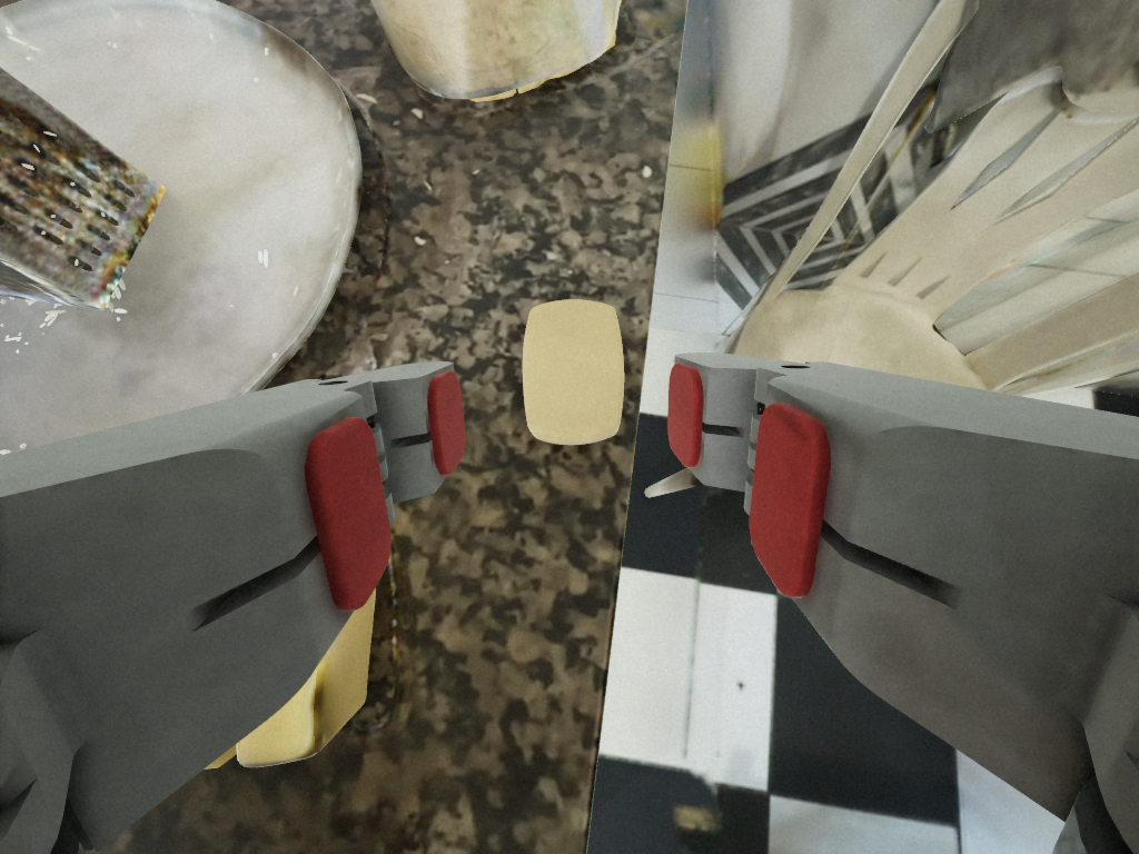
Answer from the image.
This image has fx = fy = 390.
Looking at the picture, what's the actual width of the pale yellow cheese block at column 563, row 369?
=> 2.1 inches.
What is the true length of the pale yellow cheese block at column 563, row 369, not its size in pixels?
=> 3.1 inches.
Which of the pale yellow cheese block at column 563, row 369 and the beige chair is the camera farther from?
=> The beige chair.
